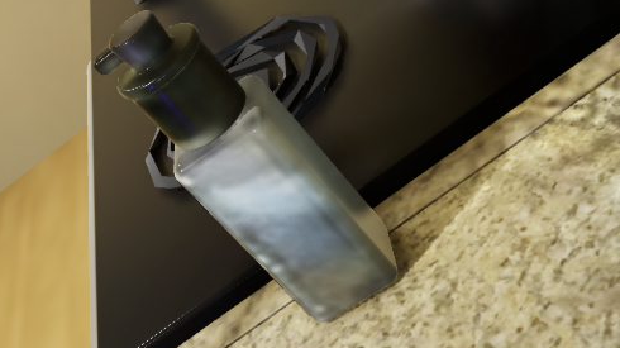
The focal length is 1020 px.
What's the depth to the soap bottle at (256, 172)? 482mm
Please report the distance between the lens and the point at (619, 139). 504mm
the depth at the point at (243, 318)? 591mm
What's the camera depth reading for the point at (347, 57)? 705mm
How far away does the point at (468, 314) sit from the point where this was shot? 485mm
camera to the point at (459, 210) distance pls 540mm
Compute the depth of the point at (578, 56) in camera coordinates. 567mm
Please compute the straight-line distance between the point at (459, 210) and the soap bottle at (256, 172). 121mm
